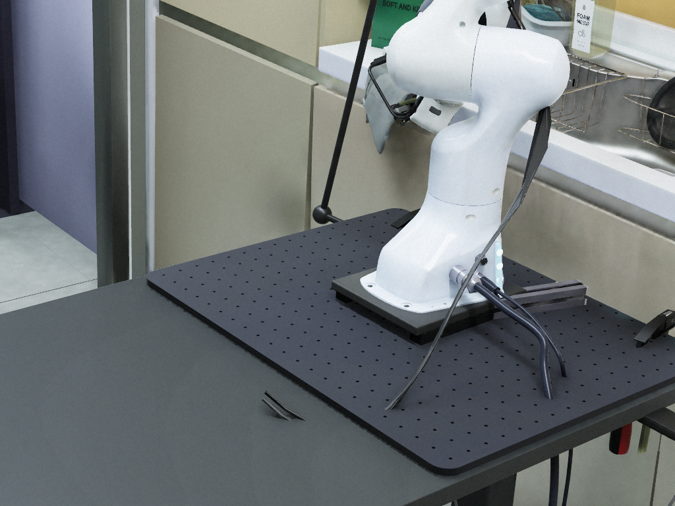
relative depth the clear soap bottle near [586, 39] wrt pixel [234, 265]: 0.8 m
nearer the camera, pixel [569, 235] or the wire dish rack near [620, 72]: Pixel [569, 235]
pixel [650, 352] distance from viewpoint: 2.0 m
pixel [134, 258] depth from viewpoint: 3.7 m
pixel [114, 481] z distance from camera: 1.7 m
